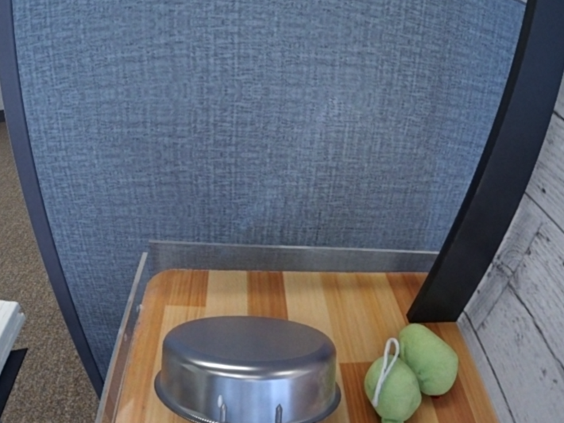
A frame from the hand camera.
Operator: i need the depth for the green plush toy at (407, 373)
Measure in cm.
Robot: 18.5
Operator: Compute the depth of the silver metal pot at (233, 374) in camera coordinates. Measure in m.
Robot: 0.132
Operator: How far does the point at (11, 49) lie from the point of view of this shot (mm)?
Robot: 201
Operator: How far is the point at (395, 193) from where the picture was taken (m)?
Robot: 0.310
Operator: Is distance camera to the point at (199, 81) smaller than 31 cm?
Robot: Yep.
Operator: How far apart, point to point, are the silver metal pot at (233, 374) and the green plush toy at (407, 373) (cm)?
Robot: 10.9
